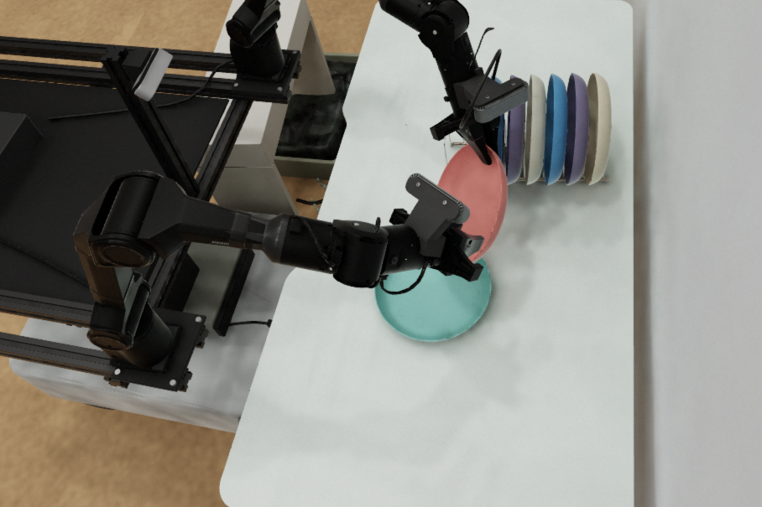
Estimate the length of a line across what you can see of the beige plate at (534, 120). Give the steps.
True size: about 18.3 cm
Edges: (535, 75), (535, 181)
Size in the image = 181 - 75 = 106 px
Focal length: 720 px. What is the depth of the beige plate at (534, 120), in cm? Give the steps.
Distance from the camera = focal length * true size / size in the image = 720 * 18.3 / 106 = 124.3 cm
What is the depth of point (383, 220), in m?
1.342
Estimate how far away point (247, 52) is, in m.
1.392
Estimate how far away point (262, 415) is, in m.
1.155
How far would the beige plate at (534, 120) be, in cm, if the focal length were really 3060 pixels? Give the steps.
Distance from the camera = focal length * true size / size in the image = 3060 * 18.3 / 106 = 528.3 cm
